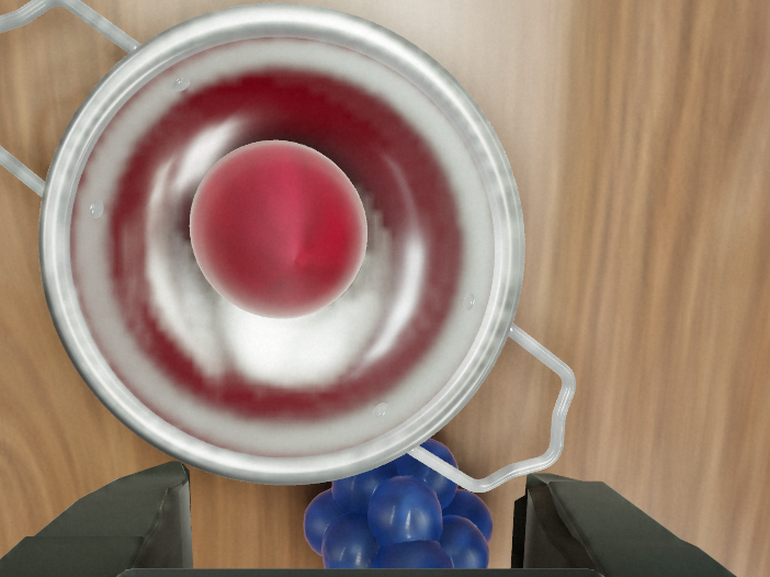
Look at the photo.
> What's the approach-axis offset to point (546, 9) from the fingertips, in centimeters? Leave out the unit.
6.4
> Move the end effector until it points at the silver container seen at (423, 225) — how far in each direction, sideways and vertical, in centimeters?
right by 1.8 and up by 4.4
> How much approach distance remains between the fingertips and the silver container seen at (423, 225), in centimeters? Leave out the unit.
5.6
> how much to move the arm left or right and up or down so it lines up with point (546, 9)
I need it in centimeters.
right by 4.7 and up by 9.4
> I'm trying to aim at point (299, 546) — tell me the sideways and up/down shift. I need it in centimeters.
left by 1.4 and down by 4.7
